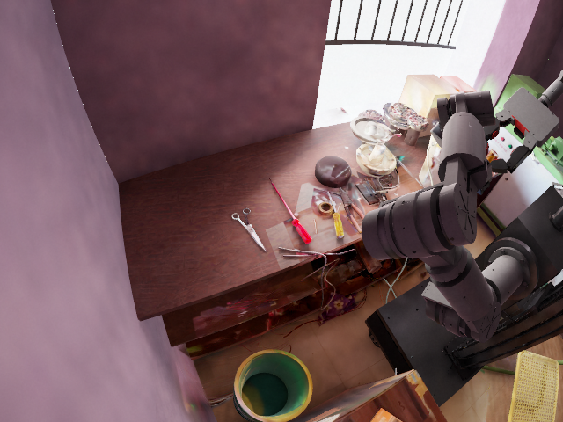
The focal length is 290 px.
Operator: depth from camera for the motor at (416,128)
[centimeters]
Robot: I'd estimate 117.9 cm.
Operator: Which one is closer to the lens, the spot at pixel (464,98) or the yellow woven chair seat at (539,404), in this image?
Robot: I'd say the spot at pixel (464,98).
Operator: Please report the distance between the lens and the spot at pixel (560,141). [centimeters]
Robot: 119.4 cm from the camera.
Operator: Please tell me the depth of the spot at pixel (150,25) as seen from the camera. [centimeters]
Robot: I'd say 66.3 cm.
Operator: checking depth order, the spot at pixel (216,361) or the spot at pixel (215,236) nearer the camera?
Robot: The spot at pixel (215,236) sits closer.
